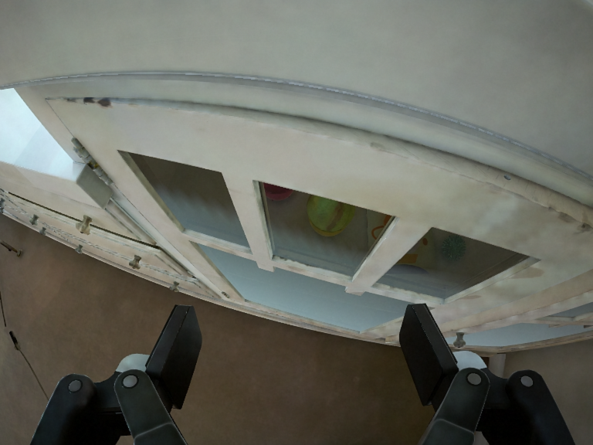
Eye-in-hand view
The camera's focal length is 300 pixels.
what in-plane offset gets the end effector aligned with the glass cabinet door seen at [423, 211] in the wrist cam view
Right by 7.9 cm, up by 2.1 cm.
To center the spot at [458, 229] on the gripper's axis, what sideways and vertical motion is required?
Right by 10.8 cm, up by 0.8 cm.
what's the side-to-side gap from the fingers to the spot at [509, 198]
Right by 11.7 cm.
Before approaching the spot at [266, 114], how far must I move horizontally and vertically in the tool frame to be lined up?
Left by 1.8 cm, up by 7.7 cm.
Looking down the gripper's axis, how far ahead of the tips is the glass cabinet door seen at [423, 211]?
6.4 cm.
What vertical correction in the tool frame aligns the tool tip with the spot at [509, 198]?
Up by 4.2 cm.
